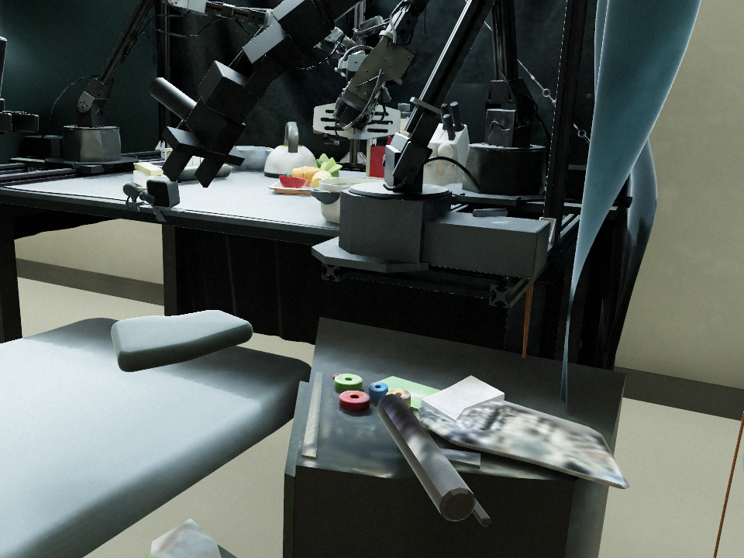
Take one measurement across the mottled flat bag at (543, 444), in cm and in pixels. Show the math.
Physical span ≈ 21.7 cm
Opposite edges: (429, 395), (626, 481)
Span in the image = √((626 − 429)² + (481 − 395)²) = 215 px
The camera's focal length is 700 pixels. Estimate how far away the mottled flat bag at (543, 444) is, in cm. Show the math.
Distance from the camera = focal length × physical span / span in the image = 700 × 21.7 / 215 = 70.7 cm
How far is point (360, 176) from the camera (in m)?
1.651
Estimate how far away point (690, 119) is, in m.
2.049
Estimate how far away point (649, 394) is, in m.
2.260
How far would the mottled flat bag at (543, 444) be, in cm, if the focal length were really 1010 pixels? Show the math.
Distance from the camera = focal length × physical span / span in the image = 1010 × 21.7 / 215 = 101.9 cm
